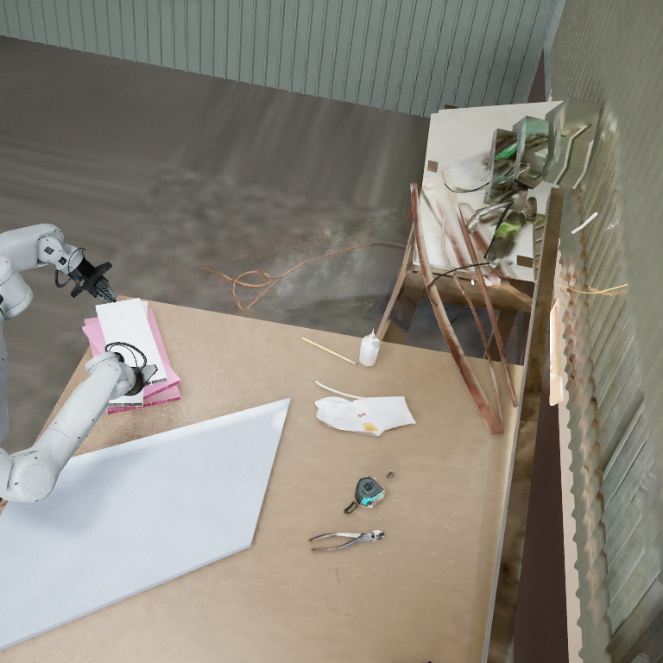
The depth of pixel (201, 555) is two hundred five centimetres.
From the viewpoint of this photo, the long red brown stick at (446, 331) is two hundred seventy-one centimetres away.
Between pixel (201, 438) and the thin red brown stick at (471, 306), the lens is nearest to pixel (201, 438).
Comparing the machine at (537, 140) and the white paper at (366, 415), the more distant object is the machine.
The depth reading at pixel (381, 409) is two hundred forty-five centimetres.
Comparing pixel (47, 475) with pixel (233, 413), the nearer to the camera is pixel (47, 475).
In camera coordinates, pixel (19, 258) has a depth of two hundred thirty centimetres.
